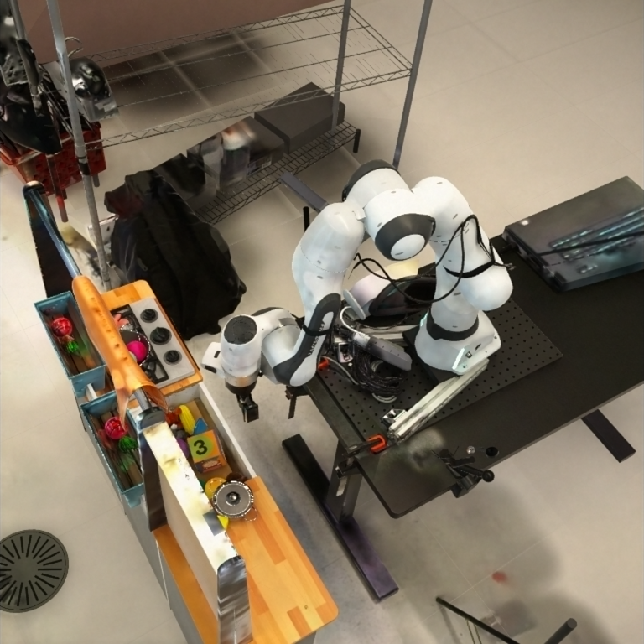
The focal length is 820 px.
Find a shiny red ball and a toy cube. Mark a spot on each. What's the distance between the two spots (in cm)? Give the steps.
Shiny red ball: at (117, 430), depth ≈ 190.9 cm
Toy cube: at (210, 455), depth ≈ 209.4 cm
Gap across the image ≈ 21.0 cm
Depth gap = 209.4 - 190.9 = 18.5 cm
Distance = √(gap across the image² + depth gap²) = √(21.0² + 18.5²) = 28.0 cm
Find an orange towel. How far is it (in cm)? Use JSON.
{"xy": [108, 339], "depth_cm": 165.0}
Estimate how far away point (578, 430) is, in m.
2.895
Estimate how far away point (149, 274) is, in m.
2.824
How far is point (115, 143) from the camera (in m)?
2.570
